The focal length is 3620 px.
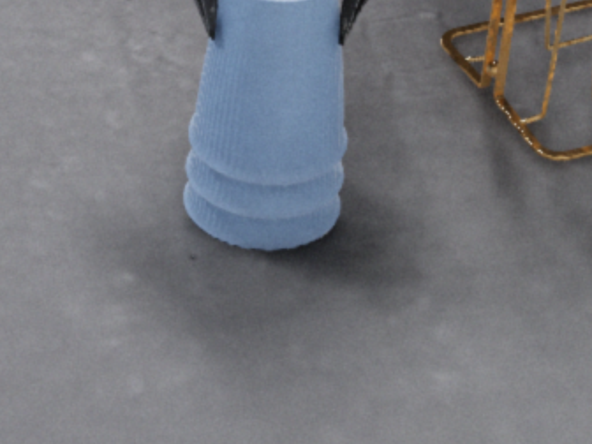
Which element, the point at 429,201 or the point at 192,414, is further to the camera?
the point at 429,201

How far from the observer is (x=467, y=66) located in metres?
2.05

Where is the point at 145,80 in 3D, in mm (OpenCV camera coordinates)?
(-84, -79, 2022)

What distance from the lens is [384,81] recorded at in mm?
2038

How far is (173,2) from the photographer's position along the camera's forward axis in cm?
208.5

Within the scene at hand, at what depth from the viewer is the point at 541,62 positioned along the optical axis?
2.06 meters

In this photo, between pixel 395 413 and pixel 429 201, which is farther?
pixel 429 201

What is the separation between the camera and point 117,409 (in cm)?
179.8

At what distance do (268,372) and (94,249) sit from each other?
0.13 meters

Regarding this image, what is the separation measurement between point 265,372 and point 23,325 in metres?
0.13

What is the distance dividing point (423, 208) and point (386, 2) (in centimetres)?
19.6

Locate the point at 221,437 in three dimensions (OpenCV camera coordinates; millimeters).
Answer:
(-37, 106, 1786)

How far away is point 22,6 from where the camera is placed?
207.0cm

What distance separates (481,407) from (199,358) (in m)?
0.14

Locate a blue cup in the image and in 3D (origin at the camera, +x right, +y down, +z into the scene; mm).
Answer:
(277, 141), at (-10, -41, 1869)

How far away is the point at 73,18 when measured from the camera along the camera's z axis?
6.773ft

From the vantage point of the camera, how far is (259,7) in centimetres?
183.0
